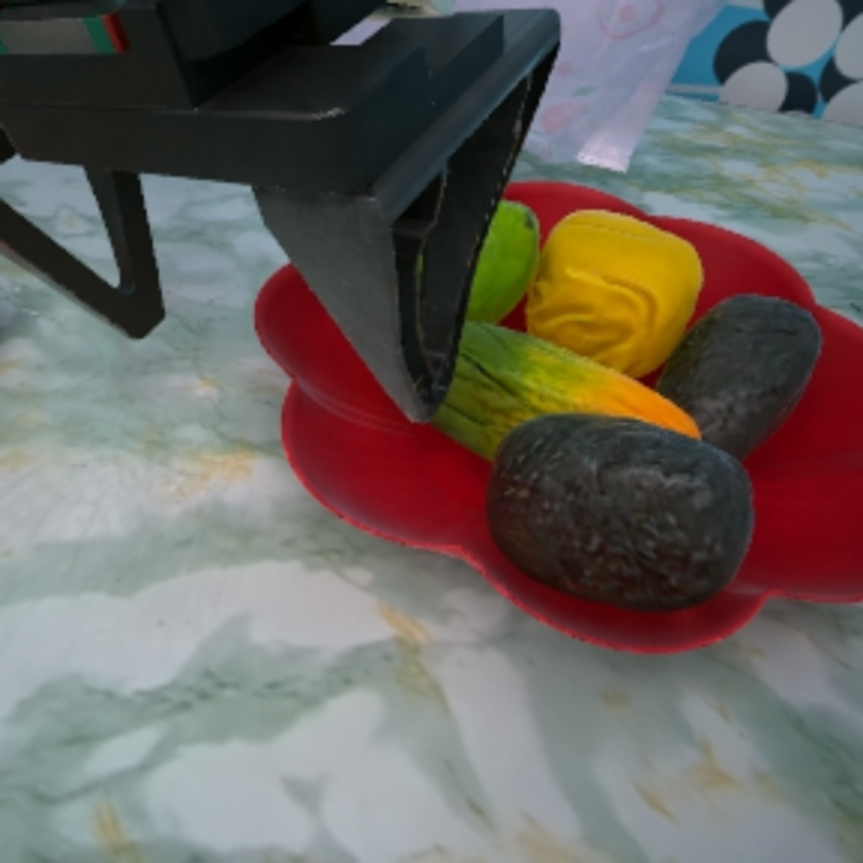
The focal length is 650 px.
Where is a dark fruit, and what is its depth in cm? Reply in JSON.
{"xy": [564, 519], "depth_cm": 19.3}
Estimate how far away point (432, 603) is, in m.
0.231
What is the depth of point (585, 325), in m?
0.272
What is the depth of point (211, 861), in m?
0.175
